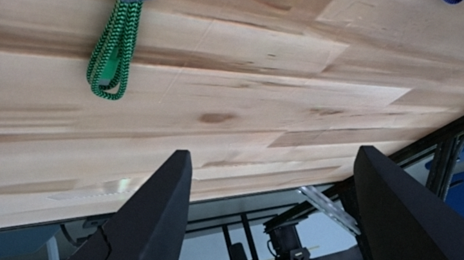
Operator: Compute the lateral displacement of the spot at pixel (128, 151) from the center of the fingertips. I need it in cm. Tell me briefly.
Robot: Looks like 11.1 centimeters left.
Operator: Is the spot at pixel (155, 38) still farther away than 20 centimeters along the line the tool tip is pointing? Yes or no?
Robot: no
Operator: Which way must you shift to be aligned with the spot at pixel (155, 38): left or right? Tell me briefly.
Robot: Looks like left.
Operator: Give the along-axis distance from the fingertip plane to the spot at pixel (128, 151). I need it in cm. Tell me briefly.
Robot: Still 14.1 centimeters.
